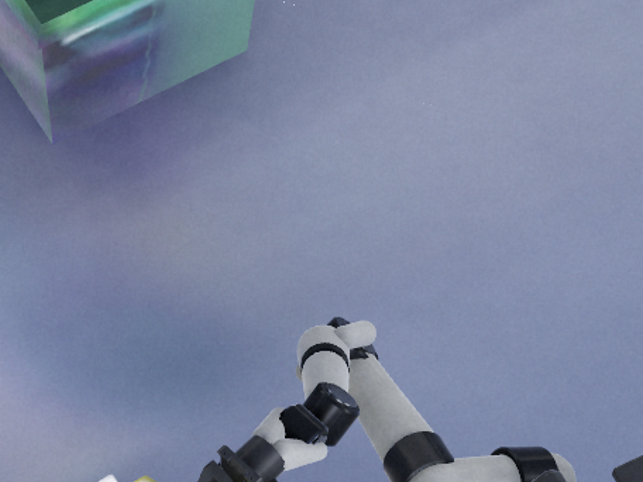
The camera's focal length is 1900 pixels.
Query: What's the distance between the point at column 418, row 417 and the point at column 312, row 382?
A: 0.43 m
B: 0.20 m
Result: B
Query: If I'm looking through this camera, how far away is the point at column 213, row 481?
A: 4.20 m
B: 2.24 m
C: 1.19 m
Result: B
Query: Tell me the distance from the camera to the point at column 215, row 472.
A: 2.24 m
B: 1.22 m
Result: A
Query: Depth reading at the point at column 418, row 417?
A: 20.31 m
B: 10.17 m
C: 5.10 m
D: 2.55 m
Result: D
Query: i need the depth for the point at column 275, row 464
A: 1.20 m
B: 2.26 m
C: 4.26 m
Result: B
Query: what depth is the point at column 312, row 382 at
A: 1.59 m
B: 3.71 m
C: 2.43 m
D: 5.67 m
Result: C
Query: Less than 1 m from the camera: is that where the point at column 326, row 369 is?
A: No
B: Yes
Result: A
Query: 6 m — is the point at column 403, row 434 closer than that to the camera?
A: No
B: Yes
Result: B
